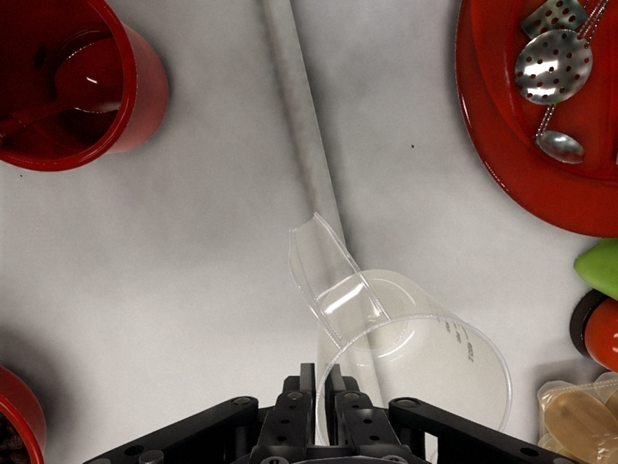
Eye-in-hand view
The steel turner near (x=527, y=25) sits 263 mm from the camera.
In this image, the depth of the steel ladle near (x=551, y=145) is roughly 281 mm.
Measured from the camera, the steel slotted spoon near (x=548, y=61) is 260 mm away.
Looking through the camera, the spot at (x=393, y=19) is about 265 mm away.
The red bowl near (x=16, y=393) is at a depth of 277 mm.
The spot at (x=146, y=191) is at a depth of 279 mm.
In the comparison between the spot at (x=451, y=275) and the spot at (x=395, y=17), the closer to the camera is the spot at (x=395, y=17).
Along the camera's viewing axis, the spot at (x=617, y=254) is 287 mm out.
